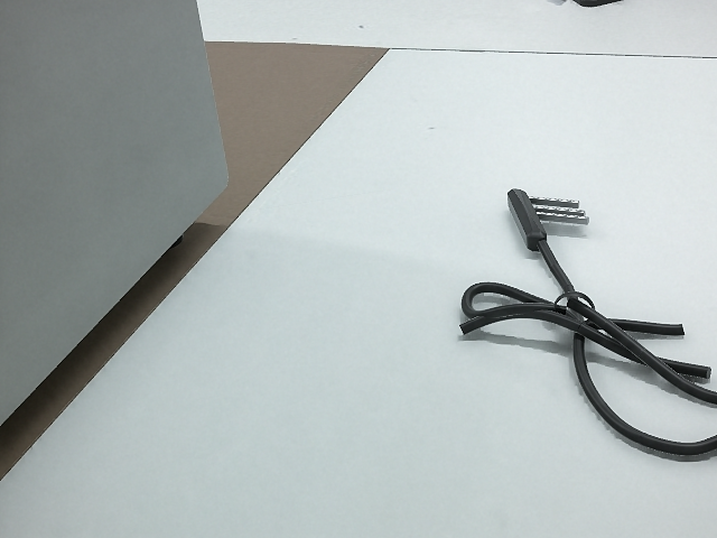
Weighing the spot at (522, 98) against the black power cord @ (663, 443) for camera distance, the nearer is the black power cord @ (663, 443).
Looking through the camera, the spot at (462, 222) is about 73.6 centimetres away.
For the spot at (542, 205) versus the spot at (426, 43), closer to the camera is the spot at (542, 205).
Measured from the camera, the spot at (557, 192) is 75.3 centimetres away.
